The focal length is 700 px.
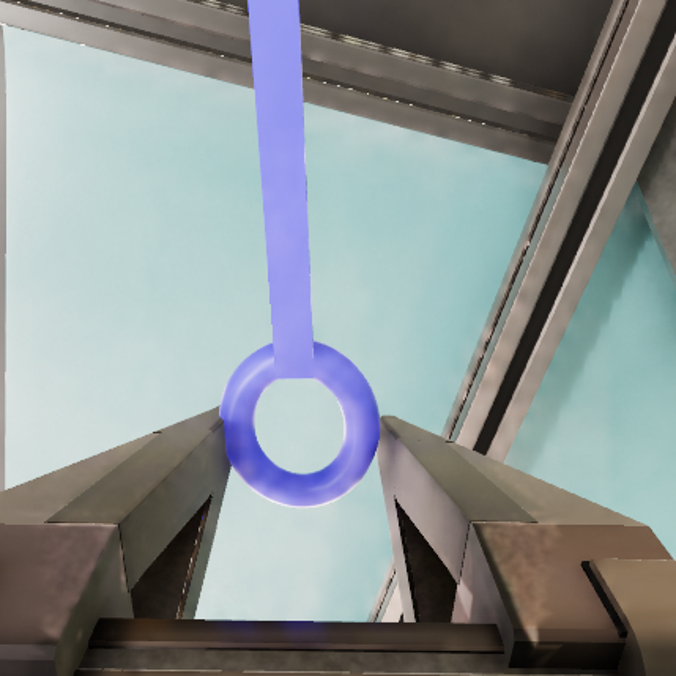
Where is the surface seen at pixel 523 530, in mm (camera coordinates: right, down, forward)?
(25, 26, 94)

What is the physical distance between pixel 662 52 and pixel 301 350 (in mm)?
129

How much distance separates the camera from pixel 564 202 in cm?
20.6

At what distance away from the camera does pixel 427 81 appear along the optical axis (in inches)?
8.43

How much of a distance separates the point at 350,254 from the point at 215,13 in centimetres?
9.4

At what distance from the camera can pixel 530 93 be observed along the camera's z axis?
21.5 centimetres

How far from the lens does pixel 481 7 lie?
8.76 inches

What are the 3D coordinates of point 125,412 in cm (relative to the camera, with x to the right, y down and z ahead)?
(-9.2, 3.2, 29.8)

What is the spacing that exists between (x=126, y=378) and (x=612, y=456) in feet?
0.688

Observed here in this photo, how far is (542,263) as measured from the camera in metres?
0.215

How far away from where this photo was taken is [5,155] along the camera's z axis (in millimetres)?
249

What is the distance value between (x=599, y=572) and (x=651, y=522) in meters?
0.264

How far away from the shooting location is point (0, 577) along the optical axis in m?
0.078

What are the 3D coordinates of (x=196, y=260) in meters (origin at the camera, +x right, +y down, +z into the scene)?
(-0.054, -0.029, 0.265)

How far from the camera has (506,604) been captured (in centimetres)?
8.2

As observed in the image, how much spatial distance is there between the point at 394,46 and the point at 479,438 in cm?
13.6

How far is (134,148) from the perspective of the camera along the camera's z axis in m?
0.245
